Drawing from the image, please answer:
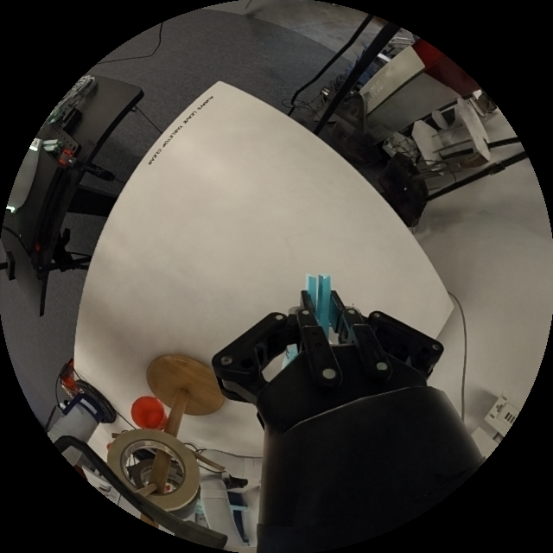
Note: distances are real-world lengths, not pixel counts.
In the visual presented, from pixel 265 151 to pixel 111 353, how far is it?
47.3 centimetres

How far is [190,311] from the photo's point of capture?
0.28 metres

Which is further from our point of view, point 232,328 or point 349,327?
point 232,328

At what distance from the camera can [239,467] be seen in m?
0.32

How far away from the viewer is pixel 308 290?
160 millimetres

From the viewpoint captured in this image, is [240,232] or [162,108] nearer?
[240,232]

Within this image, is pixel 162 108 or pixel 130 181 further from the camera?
pixel 162 108

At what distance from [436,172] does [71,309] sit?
2.29 m

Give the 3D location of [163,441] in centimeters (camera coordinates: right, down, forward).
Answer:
(-14.4, 21.1, 15.1)

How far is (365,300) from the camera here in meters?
0.32

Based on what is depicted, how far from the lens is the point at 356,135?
82.1 centimetres

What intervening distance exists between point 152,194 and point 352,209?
0.31 meters

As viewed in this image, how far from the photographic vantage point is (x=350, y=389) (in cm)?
6.8

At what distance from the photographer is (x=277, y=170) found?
0.25m

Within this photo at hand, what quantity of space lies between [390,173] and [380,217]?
1.656 ft

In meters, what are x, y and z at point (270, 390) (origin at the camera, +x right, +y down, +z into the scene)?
(-0.003, 0.047, 0.070)

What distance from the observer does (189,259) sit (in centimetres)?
26.1
